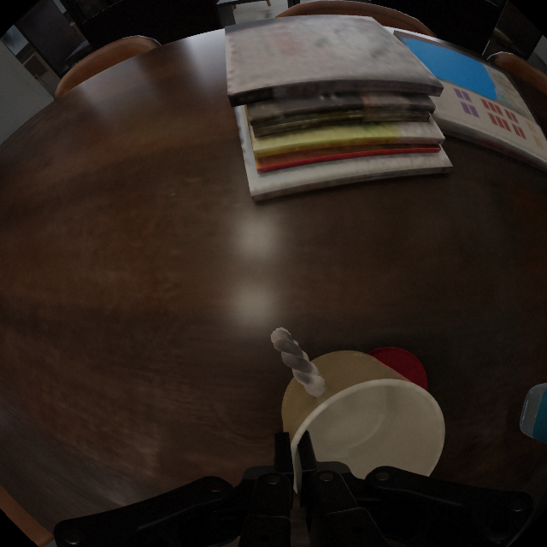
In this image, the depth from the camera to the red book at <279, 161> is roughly 223 millimetres.
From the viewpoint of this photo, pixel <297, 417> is 104 millimetres away.
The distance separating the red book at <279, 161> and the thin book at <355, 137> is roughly 79 millimetres.
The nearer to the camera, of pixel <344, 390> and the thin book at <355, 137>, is pixel <344, 390>.
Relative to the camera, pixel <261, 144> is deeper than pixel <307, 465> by 144 millimetres.
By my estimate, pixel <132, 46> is 396 millimetres from the camera.
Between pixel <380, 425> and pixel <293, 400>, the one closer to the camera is pixel <293, 400>.
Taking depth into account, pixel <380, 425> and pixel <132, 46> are 908 millimetres apart.
